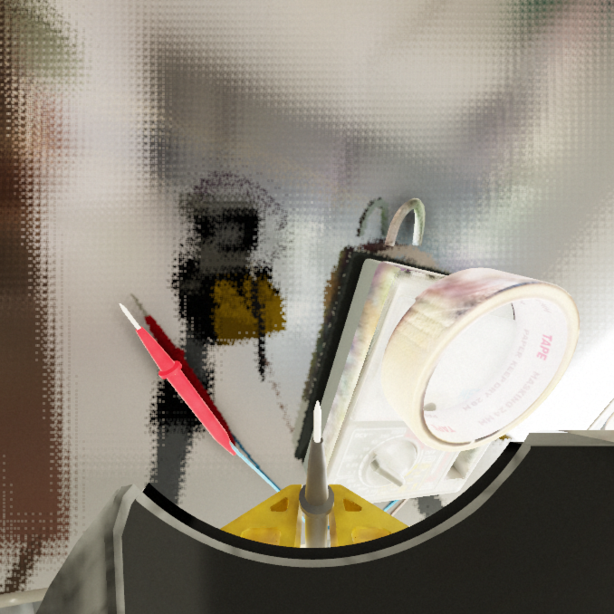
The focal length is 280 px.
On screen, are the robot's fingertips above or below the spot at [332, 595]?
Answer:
above
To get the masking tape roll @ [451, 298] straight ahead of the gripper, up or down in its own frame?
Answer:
up
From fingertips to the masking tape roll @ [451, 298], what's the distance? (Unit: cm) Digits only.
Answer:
9.3
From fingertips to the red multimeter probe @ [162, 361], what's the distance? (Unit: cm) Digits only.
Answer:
9.1
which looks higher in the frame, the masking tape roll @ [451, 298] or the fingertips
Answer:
the masking tape roll @ [451, 298]
